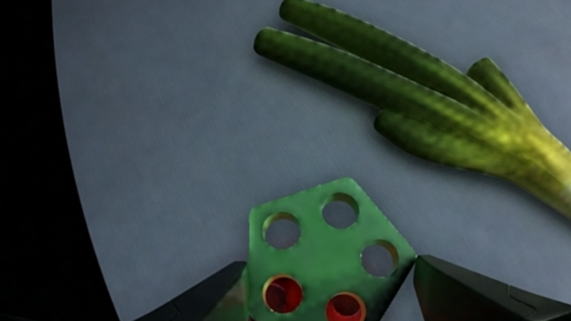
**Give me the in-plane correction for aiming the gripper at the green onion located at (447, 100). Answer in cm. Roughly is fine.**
right: 6 / up: 5

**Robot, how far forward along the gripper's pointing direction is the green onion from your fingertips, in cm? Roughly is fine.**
6

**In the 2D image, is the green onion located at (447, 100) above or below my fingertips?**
above

